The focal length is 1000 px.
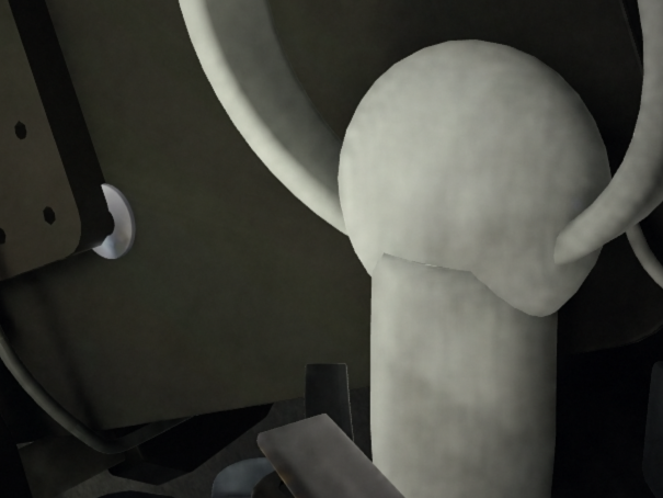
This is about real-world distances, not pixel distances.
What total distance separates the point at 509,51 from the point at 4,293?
0.214 metres

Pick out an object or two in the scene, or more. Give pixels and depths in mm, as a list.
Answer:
- controller [524, 207]: 162 mm

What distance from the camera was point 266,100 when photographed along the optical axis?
0.190 metres

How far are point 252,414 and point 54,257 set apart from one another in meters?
0.124

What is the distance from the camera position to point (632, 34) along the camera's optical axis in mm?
190

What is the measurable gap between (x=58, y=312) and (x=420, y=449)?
0.168 m

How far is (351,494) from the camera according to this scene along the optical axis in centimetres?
10.5

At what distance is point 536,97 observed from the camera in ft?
0.535

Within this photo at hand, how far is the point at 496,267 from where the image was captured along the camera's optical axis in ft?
0.546

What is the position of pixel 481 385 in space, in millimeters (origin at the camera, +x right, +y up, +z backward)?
(26, -24, -173)

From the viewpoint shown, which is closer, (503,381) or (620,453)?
(503,381)

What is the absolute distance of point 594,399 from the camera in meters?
1.181

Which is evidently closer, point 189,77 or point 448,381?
point 448,381

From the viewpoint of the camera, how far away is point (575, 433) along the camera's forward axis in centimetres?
120.5

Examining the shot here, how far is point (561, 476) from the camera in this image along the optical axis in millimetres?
1228

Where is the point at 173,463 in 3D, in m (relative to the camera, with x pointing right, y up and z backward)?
(-0.055, -0.075, -0.348)

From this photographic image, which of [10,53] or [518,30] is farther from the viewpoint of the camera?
[10,53]

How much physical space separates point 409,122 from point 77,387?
185mm
